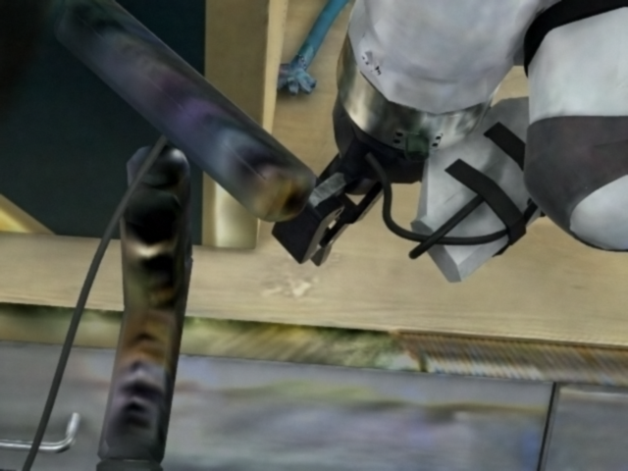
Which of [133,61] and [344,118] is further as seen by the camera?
[344,118]

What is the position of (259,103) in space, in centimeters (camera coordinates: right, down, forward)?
(-3.5, -8.4, 115.6)

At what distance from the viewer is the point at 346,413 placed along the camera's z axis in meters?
1.272

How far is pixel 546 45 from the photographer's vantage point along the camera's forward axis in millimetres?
888

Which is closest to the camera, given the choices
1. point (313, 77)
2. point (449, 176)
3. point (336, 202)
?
point (449, 176)

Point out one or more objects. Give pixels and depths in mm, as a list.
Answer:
- curved blue rod [297, 78]: 1357 mm

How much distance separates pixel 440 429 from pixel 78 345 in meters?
0.260

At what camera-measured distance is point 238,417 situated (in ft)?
4.208

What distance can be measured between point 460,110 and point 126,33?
0.179 meters

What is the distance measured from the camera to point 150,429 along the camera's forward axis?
2.832 feet

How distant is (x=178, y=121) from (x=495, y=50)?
0.160 m

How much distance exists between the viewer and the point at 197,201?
1.216m

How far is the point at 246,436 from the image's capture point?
1.297 m

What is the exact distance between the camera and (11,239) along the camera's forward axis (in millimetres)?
1244

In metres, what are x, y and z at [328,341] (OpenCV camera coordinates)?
(0.009, 0.071, 1.207)

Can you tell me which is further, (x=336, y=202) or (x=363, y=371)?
(x=363, y=371)

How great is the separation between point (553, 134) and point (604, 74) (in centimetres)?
3.7

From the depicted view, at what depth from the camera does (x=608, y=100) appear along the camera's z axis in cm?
84.9
